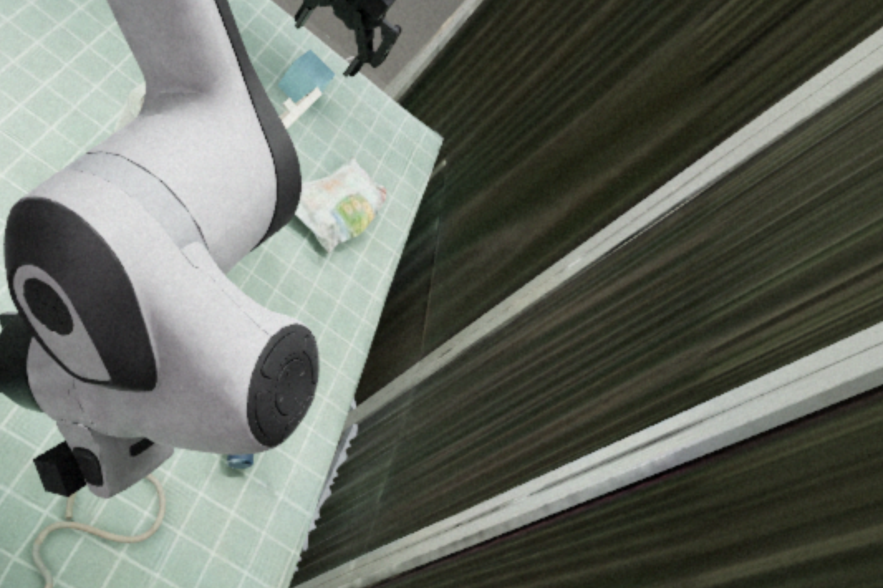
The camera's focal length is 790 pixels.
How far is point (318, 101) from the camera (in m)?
1.19
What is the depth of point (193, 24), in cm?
39.4
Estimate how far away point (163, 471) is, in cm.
80.2
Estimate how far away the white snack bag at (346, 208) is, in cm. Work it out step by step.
Real size: about 8.9 cm
Edges: (321, 179), (364, 229)
Size in the image = sqrt((364 - 321)^2 + (229 - 179)^2) = 66 px
Depth = focal length * real size / size in the image = 790 * 8.9 / 66 = 106.5 cm
